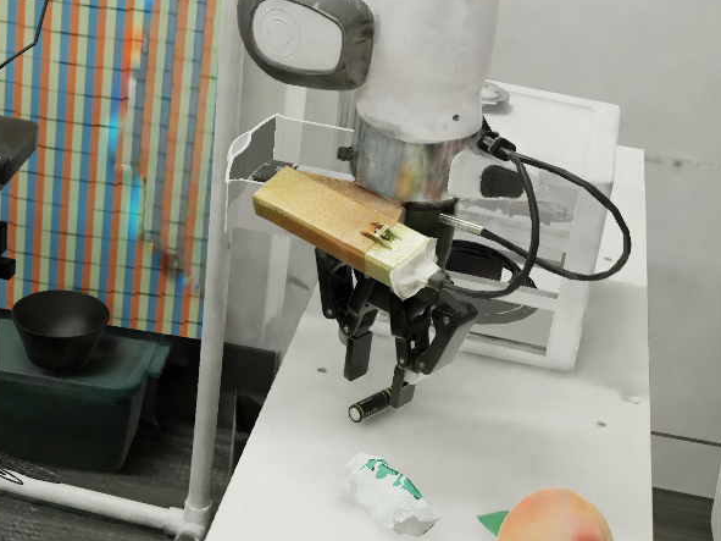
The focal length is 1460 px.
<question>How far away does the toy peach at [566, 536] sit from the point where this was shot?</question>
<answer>90 centimeters.</answer>
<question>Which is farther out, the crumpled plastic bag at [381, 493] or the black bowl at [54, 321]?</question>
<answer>Probably the black bowl.</answer>
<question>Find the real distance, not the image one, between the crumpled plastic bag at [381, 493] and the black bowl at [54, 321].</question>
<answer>Looks like 146 centimeters.</answer>
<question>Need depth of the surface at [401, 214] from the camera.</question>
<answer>97 centimeters, roughly.</answer>
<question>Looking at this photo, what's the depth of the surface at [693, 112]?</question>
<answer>Estimated at 233 centimeters.</answer>
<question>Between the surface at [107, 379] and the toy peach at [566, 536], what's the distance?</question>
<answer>Estimated: 149 centimeters.</answer>
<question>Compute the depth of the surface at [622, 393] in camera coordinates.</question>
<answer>I'd estimate 119 centimeters.</answer>
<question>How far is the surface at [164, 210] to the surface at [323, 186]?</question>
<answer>Straight line: 135 centimeters.</answer>
